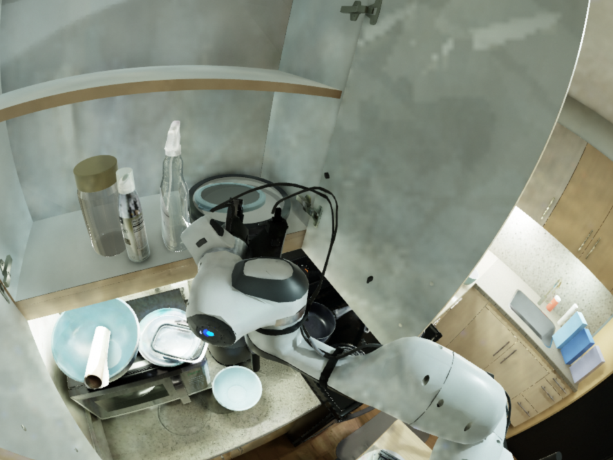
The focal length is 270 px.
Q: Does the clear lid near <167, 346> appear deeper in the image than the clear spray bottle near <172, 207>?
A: yes
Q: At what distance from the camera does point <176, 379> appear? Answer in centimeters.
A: Approximately 67.8 cm.
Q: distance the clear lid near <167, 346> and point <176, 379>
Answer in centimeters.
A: Just about 11.0 cm.
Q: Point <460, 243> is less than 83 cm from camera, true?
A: yes
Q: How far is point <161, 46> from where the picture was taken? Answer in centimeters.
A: The depth is 49.7 cm.
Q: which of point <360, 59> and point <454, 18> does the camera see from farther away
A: Point <360, 59> is the farther one.
